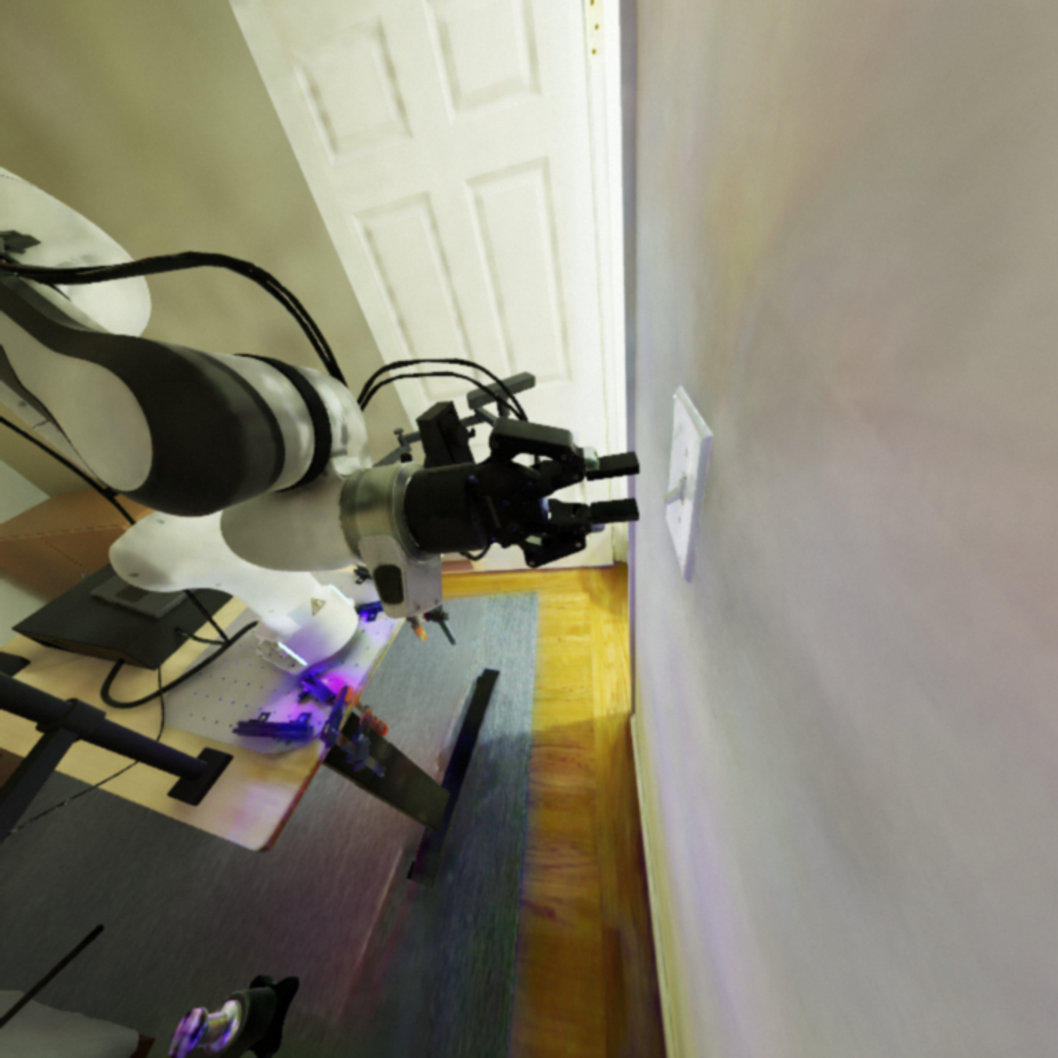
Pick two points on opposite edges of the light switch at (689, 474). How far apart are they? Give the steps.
True size ≈ 12.6 cm
Edges: (682, 575), (694, 407)
Size in the image = √((694 − 682)² + (575 − 407)²) = 168 px
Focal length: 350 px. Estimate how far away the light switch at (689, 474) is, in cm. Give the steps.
Distance = focal length × true size ÷ size in the image = 350 × 12.6 ÷ 168 = 26.2 cm
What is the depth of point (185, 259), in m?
0.208
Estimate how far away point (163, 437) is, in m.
0.182
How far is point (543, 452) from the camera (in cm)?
24.3
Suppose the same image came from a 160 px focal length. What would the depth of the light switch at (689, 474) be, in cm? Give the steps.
Distance = focal length × true size ÷ size in the image = 160 × 12.6 ÷ 168 = 12.0 cm
